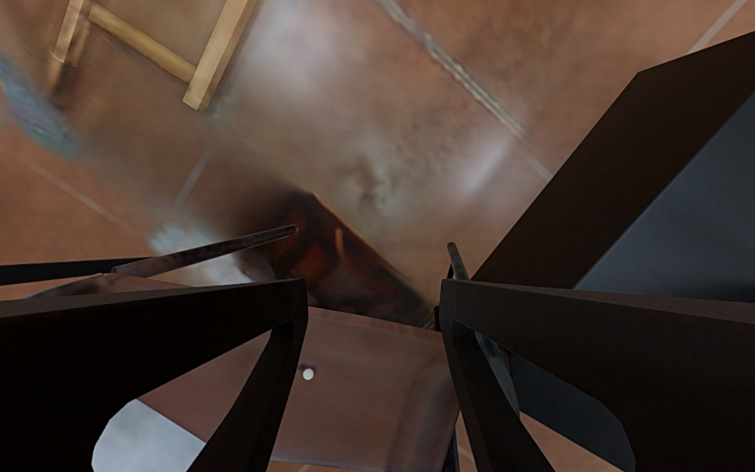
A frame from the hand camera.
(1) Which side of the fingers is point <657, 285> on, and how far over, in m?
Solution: right by 0.349 meters
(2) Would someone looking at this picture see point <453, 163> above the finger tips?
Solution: yes
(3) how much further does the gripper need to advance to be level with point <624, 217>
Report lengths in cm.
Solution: 25.1 centimeters
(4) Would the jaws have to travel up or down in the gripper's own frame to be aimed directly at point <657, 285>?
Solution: down
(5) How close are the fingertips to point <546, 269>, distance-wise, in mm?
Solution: 397 millimeters
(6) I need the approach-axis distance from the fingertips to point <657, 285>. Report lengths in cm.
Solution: 23.5 centimeters
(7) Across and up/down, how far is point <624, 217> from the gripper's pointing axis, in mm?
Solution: right by 302 millimeters; down by 22 millimeters
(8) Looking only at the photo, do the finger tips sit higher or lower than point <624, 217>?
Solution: lower
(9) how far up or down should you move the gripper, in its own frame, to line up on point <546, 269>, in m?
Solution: down by 0.107 meters
